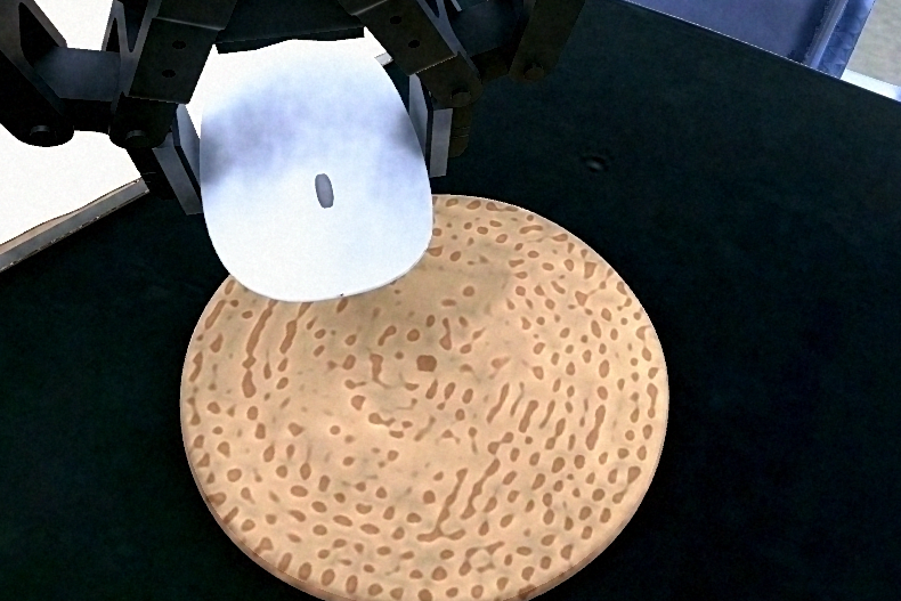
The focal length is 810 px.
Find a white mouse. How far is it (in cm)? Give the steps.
Position in the image: (349, 157)
Edges: (200, 192), (420, 148)
Apparent span = sqrt((420 - 200)^2 + (192 - 148)^2) = 224 px
Real span ≈ 6.0 cm
Depth = focal length * real span / apparent span = 810 * 6.0 / 224 = 21.7 cm
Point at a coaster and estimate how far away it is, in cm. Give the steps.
Position in the image: (469, 459)
Edges: (206, 505), (654, 329)
Apparent span = sqrt((654 - 206)^2 + (505 - 329)^2) = 481 px
Real span ≈ 15.1 cm
Depth = focal length * real span / apparent span = 810 * 15.1 / 481 = 25.4 cm
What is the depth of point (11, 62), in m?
0.157
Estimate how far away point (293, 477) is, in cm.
23.6
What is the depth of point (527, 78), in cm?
20.2
